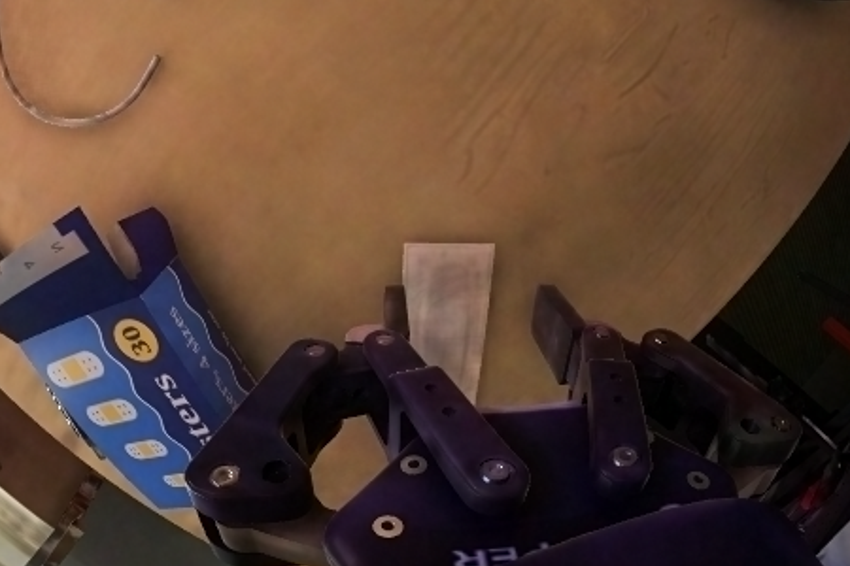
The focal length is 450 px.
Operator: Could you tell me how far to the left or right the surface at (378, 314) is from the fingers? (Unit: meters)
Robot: 0.035 m left.
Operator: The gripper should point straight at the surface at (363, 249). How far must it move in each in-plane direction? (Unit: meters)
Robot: 0.040 m left, 0.019 m up.
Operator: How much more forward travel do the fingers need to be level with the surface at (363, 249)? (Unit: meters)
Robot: 0.009 m.
